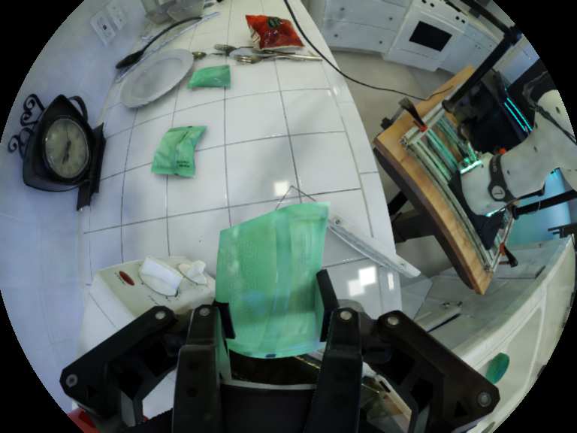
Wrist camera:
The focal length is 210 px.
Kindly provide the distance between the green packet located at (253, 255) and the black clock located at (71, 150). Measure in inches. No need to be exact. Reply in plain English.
Around 17 inches, point to point.
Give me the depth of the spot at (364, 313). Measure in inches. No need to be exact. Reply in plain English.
3 inches from the camera.
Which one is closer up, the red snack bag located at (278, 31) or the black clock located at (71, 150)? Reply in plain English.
Going with the black clock.
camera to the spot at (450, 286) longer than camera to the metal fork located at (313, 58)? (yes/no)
Yes.
